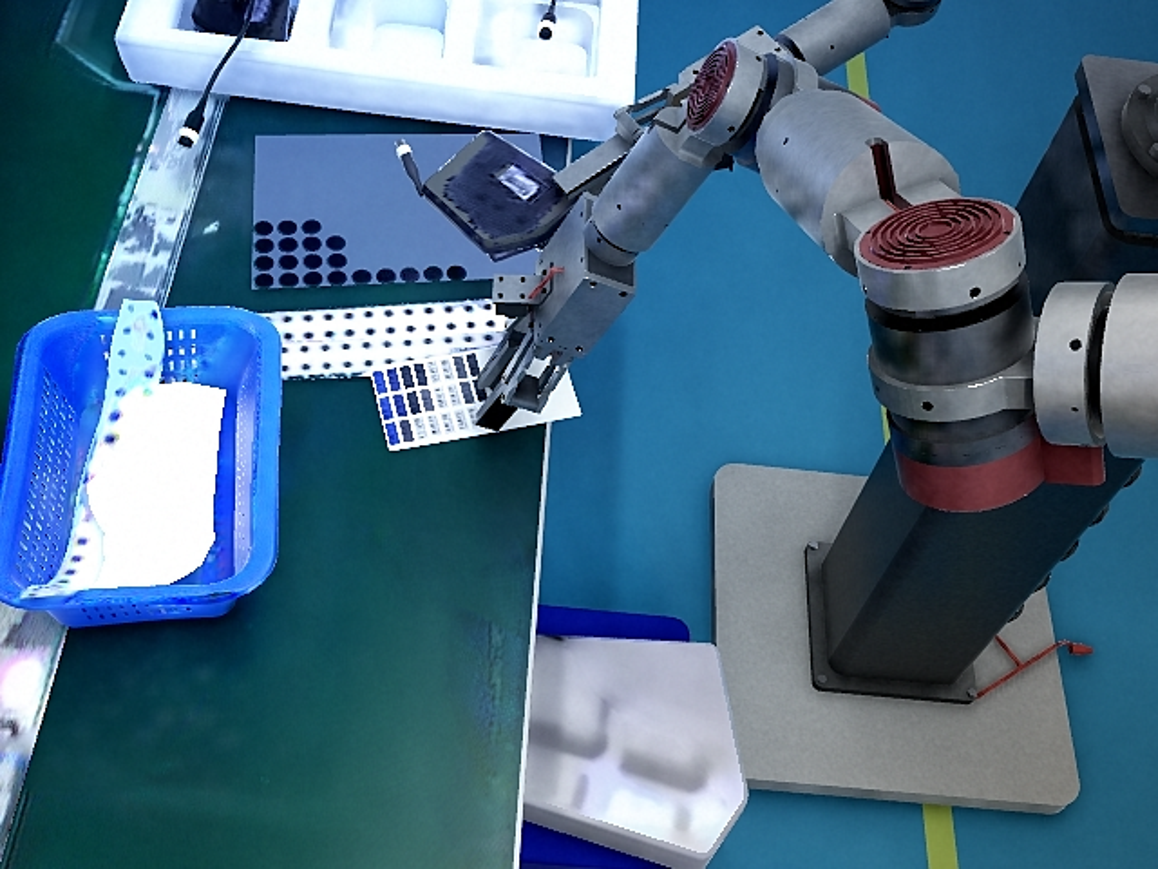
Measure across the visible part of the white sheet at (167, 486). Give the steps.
Actual size ≈ 9.0 cm
Endpoints: (90, 481), (213, 490)
Size in pixels = √((213 - 90)² + (490 - 481)²) = 123 px
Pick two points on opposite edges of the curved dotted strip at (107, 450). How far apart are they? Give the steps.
Actual size ≈ 22.6 cm
Endpoints: (57, 595), (157, 307)
Size in pixels = √((157 - 57)² + (595 - 307)²) = 305 px
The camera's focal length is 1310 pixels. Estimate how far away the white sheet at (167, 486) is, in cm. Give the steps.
Depth = focal length × actual size / size in pixels = 1310 × 9.0 / 123 = 95.9 cm
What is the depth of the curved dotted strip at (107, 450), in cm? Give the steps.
Depth = focal length × actual size / size in pixels = 1310 × 22.6 / 305 = 97.1 cm
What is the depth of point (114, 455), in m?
1.003
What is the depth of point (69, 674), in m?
0.915
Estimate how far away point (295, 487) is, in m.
1.019
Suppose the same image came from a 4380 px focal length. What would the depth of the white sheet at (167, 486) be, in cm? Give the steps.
Depth = focal length × actual size / size in pixels = 4380 × 9.0 / 123 = 320.5 cm
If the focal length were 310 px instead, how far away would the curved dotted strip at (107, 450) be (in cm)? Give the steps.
Depth = focal length × actual size / size in pixels = 310 × 22.6 / 305 = 23.0 cm
